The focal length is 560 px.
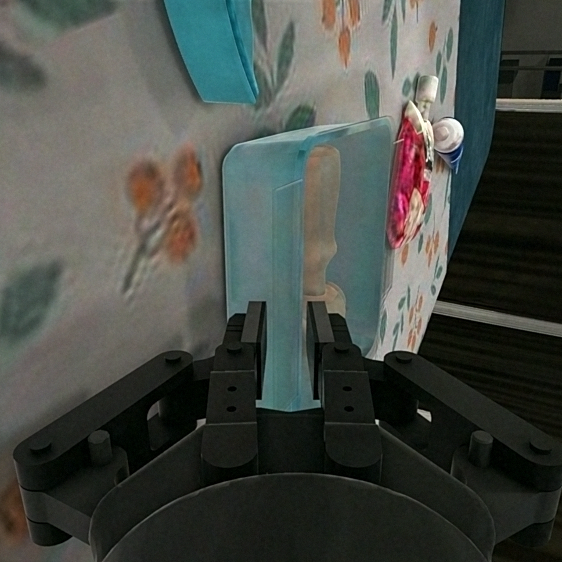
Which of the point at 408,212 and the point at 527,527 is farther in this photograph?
the point at 408,212

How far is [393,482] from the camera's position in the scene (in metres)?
0.121

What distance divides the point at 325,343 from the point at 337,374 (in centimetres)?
3.1

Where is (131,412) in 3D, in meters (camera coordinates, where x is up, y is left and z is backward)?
(-0.035, 0.039, -0.147)

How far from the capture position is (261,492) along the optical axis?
8.2 cm

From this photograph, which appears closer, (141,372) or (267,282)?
(141,372)

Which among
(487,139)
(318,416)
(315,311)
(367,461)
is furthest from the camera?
(487,139)

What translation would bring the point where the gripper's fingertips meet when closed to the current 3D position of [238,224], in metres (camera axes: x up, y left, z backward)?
(0.042, 0.020, -0.015)

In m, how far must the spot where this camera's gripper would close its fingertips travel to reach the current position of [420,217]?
0.320

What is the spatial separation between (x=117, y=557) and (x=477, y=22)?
0.760 m

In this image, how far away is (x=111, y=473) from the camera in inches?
5.23

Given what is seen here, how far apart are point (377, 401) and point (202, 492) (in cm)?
9.4

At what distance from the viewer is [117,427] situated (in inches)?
5.62

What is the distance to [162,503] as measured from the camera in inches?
4.53

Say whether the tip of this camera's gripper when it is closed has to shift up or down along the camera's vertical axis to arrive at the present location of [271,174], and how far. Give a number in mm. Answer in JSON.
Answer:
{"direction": "up", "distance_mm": 60}

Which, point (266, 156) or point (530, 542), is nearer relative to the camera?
point (530, 542)

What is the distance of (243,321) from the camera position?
8.06 inches

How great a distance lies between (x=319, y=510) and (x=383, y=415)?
97 millimetres

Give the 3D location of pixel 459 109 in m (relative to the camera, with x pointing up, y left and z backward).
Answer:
(0.211, -0.218, -0.682)

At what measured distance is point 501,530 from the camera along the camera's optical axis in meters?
0.124

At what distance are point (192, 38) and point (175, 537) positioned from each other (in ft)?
0.502

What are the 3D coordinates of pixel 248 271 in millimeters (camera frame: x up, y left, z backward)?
(4, 14, -232)

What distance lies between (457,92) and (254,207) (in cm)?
52.6

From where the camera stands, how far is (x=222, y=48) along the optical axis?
17.8 cm

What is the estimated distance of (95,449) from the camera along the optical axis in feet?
0.436

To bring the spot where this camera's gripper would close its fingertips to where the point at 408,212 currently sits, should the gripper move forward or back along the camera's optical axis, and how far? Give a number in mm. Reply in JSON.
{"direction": "forward", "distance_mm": 250}

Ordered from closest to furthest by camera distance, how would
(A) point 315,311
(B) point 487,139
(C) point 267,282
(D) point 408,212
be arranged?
(A) point 315,311 → (C) point 267,282 → (D) point 408,212 → (B) point 487,139
